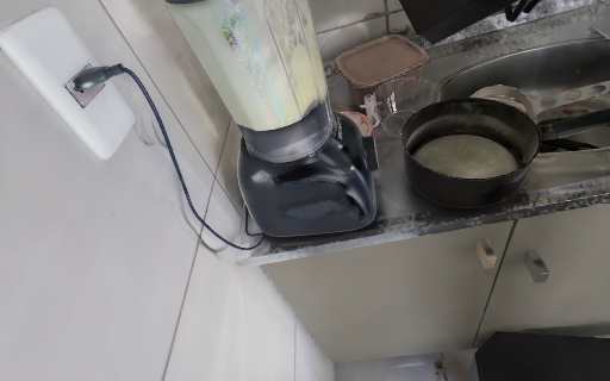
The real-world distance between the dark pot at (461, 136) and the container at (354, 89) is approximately 234 mm.
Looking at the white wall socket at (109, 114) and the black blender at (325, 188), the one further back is the black blender.
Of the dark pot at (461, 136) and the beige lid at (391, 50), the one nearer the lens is the dark pot.
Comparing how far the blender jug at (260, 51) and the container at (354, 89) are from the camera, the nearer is the blender jug.
